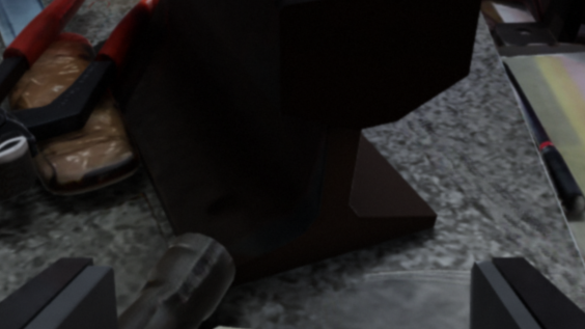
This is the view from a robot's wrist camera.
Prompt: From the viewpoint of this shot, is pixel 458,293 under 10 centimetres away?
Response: No

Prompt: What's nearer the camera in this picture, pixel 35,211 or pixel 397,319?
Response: Pixel 397,319

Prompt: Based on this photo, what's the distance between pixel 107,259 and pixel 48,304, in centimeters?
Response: About 18.5 centimetres

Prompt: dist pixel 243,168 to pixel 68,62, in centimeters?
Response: About 13.2 centimetres

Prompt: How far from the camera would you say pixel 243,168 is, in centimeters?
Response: About 27.1 centimetres

